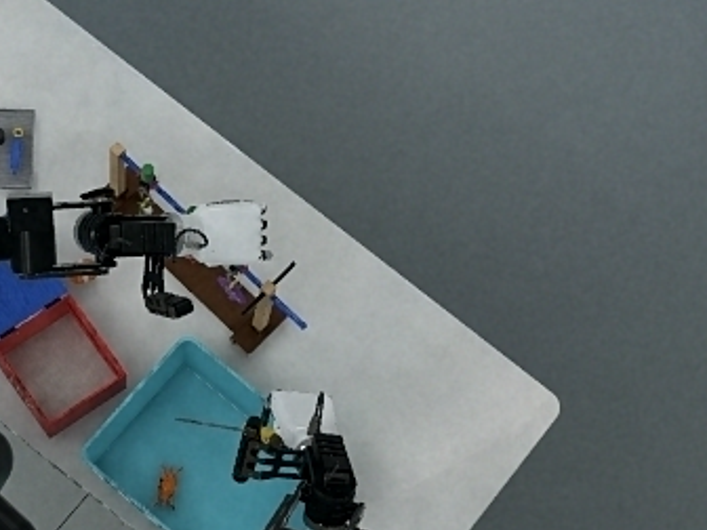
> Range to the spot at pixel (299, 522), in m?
3.07
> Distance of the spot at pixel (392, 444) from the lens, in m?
3.12
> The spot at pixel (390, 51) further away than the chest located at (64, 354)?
Yep.
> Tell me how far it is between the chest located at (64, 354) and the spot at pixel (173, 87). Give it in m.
1.02
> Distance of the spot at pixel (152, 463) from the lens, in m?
3.07
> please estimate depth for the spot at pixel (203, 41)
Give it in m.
4.05
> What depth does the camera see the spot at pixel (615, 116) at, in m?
4.09
